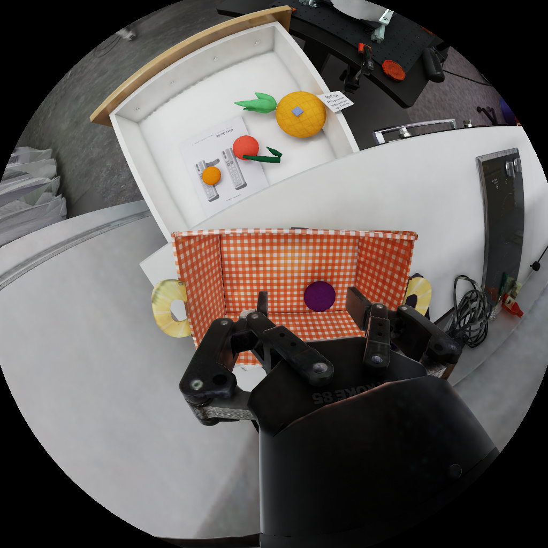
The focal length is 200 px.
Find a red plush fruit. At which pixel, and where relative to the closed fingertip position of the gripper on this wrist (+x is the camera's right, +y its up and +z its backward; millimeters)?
(240, 146), offset (-90, 256, -141)

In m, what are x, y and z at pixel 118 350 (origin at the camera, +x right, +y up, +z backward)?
(-0.257, -0.127, -0.241)

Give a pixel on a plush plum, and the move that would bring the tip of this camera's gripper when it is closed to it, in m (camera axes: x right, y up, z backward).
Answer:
(314,295), offset (0.029, -0.011, -0.106)

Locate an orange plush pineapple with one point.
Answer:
[301, 110]

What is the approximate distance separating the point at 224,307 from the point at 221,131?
0.359 m

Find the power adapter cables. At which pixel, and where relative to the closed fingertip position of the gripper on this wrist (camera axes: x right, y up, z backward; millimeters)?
(461, 341), offset (519, -178, -200)

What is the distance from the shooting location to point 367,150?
0.738 ft

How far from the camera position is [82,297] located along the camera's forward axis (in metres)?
0.209

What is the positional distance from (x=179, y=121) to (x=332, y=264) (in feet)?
1.463

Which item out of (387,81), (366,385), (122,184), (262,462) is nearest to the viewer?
(262,462)

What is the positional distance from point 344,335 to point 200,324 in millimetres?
209

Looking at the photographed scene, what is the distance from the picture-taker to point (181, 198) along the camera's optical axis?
15.55 inches

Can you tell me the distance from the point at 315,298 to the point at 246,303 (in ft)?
0.361

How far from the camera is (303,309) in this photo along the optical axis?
12.68 inches

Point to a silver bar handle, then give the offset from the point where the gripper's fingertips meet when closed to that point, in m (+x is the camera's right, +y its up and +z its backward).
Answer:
(378,138), offset (0.283, 0.425, -0.269)

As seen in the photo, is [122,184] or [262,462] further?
[122,184]

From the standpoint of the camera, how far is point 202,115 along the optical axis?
1.045 ft

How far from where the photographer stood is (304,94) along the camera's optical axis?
0.807 feet

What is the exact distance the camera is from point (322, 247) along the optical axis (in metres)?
0.280

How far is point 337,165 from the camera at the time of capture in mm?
236

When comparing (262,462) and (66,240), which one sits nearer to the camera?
(262,462)

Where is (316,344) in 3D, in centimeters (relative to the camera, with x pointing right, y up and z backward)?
(2.1, -3.5, -9.4)
